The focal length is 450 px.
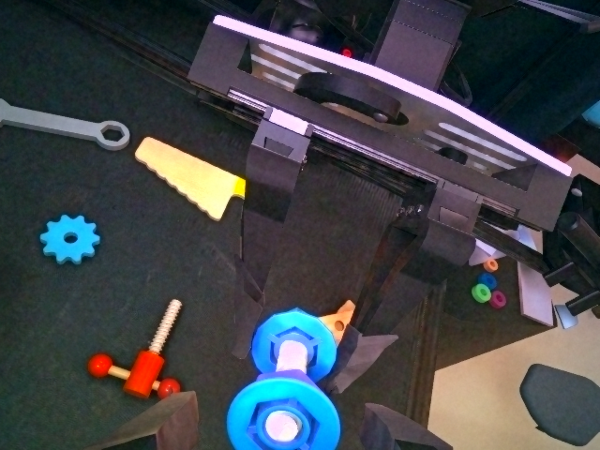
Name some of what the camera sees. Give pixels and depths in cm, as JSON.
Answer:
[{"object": "grey toy wrench", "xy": [25, 120], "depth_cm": 49.6}, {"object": "blue gear", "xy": [65, 253], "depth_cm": 44.2}, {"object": "blue ring nut", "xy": [284, 386], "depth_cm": 13.1}]

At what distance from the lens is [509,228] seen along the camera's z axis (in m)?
0.197

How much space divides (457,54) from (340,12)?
22.67 inches

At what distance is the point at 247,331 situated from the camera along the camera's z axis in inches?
6.57

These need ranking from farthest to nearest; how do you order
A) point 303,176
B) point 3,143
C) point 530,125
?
point 530,125 → point 303,176 → point 3,143

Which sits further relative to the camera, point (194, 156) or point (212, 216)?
point (194, 156)

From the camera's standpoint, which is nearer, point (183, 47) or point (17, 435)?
point (17, 435)

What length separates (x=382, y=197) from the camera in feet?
2.141

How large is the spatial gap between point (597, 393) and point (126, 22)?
3.407 feet

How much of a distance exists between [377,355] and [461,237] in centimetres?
5.5

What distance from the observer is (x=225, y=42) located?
0.531 feet

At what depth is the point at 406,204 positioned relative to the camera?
19.7 centimetres

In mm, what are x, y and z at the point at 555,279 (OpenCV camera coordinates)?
(315, 68, 549)

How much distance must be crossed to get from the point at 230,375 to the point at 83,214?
0.760ft

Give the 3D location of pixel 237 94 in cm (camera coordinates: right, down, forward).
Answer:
(-2.3, -4.9, 16.5)

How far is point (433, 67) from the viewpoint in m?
0.173

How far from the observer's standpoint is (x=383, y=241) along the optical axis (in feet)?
0.670

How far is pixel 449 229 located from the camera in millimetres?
161
